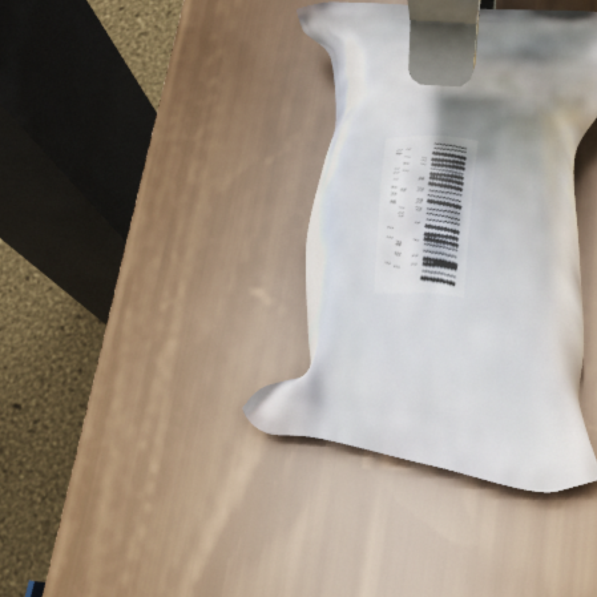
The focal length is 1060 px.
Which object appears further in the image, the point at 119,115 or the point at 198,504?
the point at 119,115

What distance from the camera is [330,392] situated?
0.361 metres

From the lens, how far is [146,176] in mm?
411

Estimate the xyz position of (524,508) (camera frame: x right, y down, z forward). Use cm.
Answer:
(7.5, 7.0, 35.3)

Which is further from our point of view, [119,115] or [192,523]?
[119,115]

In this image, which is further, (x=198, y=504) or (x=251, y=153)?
(x=251, y=153)

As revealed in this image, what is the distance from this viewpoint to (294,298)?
1.270ft

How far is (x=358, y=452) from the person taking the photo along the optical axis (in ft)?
1.204

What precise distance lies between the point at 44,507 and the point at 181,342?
1014mm

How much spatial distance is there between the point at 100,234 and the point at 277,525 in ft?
2.190

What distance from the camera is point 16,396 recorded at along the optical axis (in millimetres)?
1384

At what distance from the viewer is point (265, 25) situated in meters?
0.423

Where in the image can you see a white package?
(411, 246)

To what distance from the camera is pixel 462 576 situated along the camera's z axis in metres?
0.350

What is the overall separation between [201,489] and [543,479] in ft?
0.383

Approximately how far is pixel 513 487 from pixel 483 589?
35 millimetres

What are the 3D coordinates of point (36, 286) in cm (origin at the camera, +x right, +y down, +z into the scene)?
(-35.0, -1.6, 142.6)

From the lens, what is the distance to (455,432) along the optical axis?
1.154 feet
